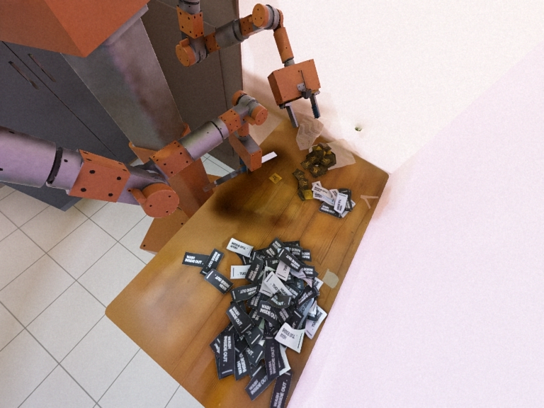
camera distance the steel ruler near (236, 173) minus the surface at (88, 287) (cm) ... -42.6
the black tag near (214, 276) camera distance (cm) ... 59.6
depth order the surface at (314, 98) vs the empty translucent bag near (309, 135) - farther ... empty translucent bag near (309, 135)
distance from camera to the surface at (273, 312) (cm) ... 54.7
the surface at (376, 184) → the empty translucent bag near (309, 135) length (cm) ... 35.6
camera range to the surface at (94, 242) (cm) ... 131.0
